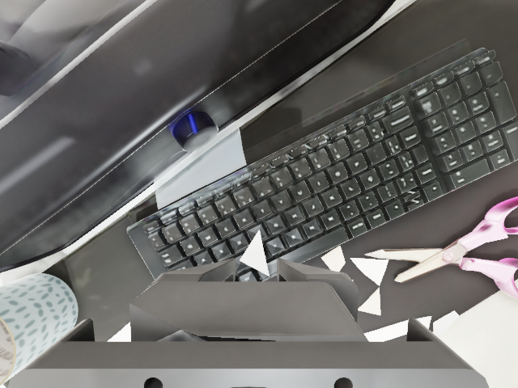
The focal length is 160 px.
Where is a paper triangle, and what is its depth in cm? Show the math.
Position in the image: (257, 259)
Edges: (241, 257), (264, 253)
Size in the image = sqrt((264 - 241)^2 + (257 - 253)^2) = 23 px
Actual size ≈ 2.1 cm
Distance from the camera = focal length * actual size / size in the image = 160 * 2.1 / 23 = 14.6 cm
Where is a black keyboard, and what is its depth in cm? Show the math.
Position in the image: (218, 223)
Edges: (153, 276), (511, 97)
Size in the image = sqrt((511 - 153)^2 + (276 - 97)^2) = 400 px
Actual size ≈ 35.4 cm
Distance from the camera = focal length * actual size / size in the image = 160 * 35.4 / 400 = 14.2 cm
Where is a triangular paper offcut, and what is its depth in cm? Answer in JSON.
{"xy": [371, 301], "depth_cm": 16.5}
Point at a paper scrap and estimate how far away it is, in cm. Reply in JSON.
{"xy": [375, 270], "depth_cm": 16.4}
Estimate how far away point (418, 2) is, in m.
0.154
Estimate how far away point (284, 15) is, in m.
0.097
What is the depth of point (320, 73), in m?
0.158
